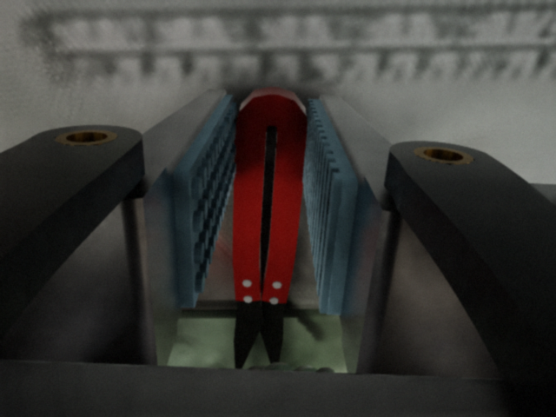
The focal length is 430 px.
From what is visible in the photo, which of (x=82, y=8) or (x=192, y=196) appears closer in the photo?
(x=192, y=196)

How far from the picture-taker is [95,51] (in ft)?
0.35

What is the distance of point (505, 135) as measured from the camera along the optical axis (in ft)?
0.39

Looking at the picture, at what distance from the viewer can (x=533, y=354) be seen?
0.77 inches

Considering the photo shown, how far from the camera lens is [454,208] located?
3.2 centimetres

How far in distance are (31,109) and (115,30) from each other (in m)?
0.03

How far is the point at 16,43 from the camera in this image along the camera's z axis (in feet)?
0.35

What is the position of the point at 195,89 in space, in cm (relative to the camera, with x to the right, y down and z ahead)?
(-2.2, -3.1, 11.3)

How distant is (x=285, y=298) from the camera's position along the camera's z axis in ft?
0.45

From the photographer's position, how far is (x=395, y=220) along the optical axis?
4.3cm

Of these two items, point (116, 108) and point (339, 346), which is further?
point (339, 346)

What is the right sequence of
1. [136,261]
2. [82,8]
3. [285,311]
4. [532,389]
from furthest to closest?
[285,311], [82,8], [136,261], [532,389]

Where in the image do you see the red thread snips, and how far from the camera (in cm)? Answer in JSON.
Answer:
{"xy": [261, 312], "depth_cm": 14.4}

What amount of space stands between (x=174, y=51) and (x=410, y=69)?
0.197ft

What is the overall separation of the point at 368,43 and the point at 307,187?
0.133ft

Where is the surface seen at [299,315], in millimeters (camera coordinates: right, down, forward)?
(8, 38, 152)

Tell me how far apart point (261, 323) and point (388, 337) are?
0.10 meters

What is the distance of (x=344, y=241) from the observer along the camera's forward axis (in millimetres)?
59
